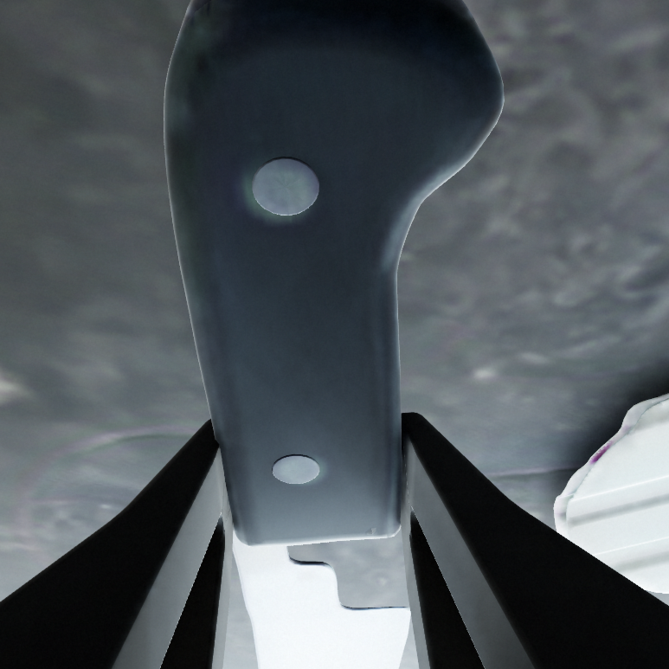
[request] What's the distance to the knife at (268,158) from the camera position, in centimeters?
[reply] 6.9
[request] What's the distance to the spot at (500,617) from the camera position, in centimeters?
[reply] 6.2
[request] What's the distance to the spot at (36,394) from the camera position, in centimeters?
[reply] 20.5
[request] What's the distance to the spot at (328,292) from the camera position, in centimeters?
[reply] 8.0
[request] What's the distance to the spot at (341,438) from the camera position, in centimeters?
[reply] 9.8
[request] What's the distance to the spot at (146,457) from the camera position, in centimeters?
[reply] 22.6
